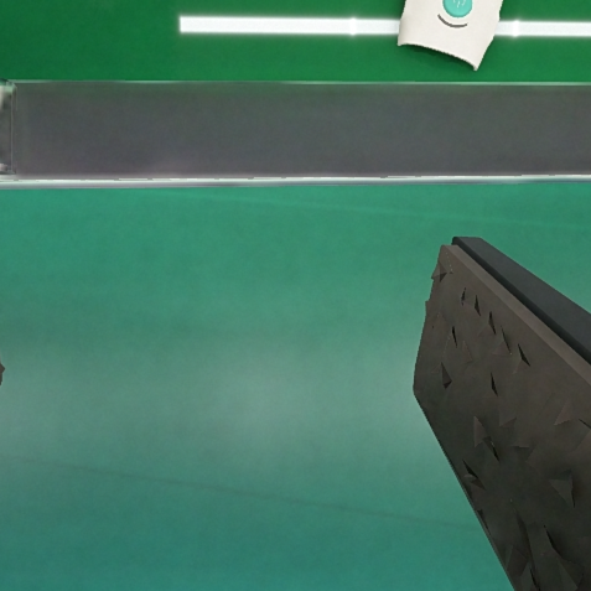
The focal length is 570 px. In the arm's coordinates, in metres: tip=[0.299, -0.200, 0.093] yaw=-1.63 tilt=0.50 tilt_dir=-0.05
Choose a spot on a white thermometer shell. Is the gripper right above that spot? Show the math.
White thermometer shell: at (451, 6)
Where the gripper would land: (223, 331)
Error right in the picture ≈ 0.085 m
Error up in the picture ≈ 0.130 m
Picture right, in the arm's axes = (cos(yaw), sin(yaw)) = (cos(-1.63), sin(-1.63)) = (-0.059, -0.998)
Picture up, in the arm's axes = (-sin(yaw), cos(yaw)) = (0.998, -0.059)
Move = error right × picture right + error up × picture up = 0.085 × (-0.059, -0.998) + 0.130 × (0.998, -0.059) = (0.125, -0.092) m
Target = tip + move = (0.299, -0.200) + (0.125, -0.092) = (0.424, -0.292) m
Distance to move = √(0.125² + (-0.092)²) = 0.155 m
Lined up (within 0.02 m)? 0.155 ≥ 0.02, so no
